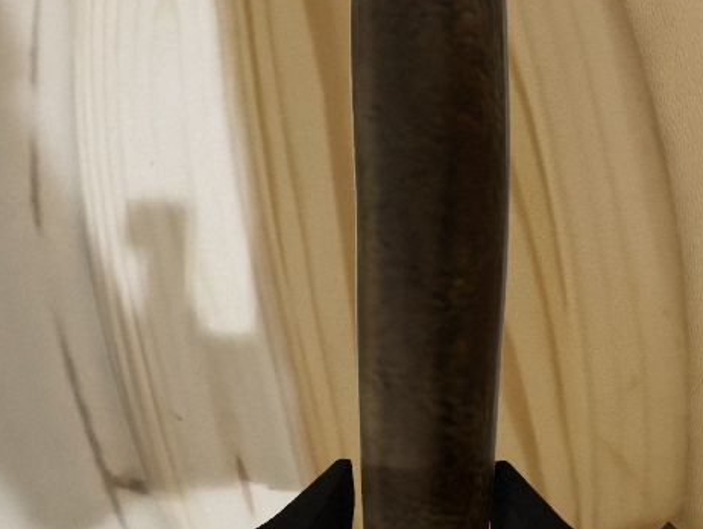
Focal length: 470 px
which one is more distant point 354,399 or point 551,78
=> Point 354,399
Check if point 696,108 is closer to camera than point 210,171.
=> Yes
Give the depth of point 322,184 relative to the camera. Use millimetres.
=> 209 millimetres
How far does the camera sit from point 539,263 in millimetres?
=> 191 millimetres
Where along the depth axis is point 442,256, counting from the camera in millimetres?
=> 76 millimetres
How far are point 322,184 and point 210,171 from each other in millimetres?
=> 58 millimetres
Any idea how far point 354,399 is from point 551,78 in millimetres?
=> 172 millimetres
